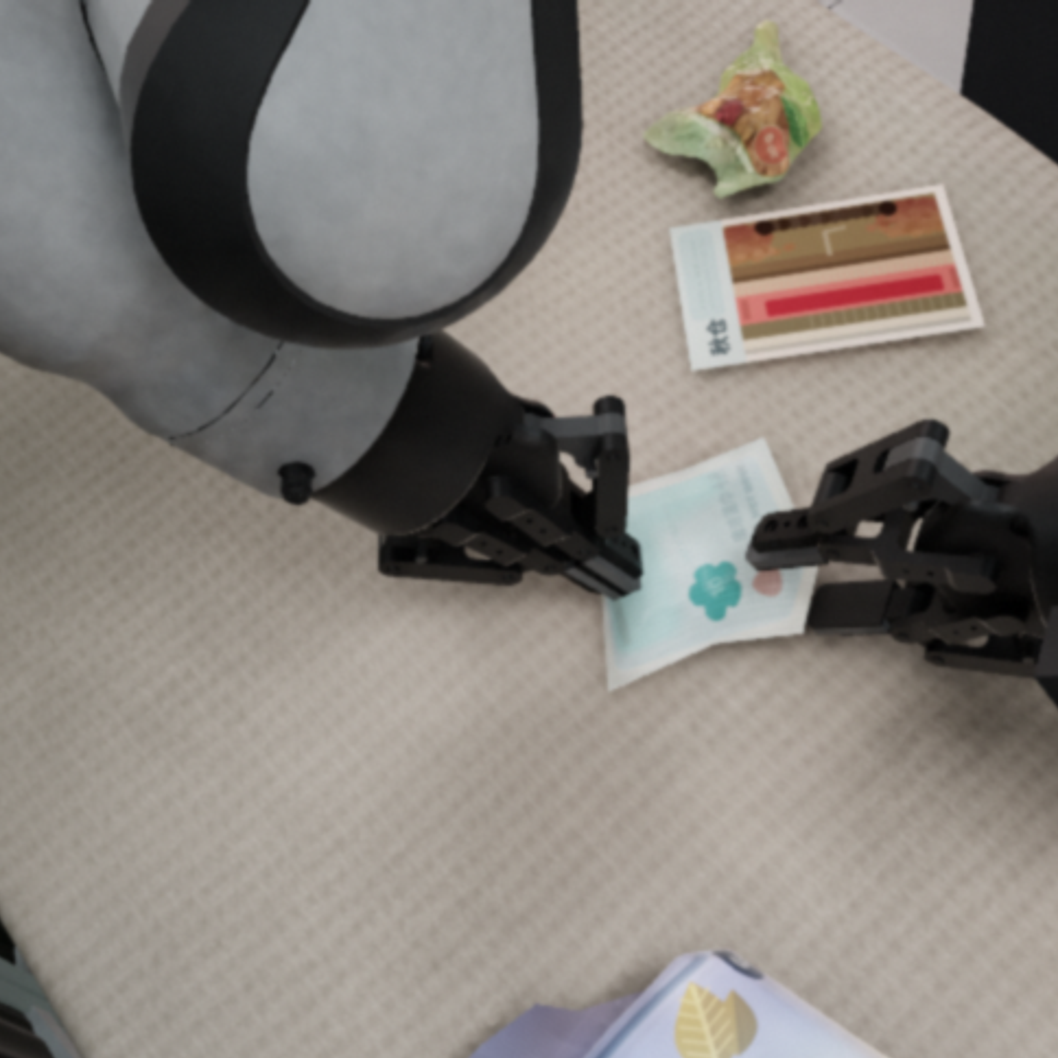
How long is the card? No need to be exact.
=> It's 14 cm long.
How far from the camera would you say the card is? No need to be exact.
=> Estimated at 67 cm.
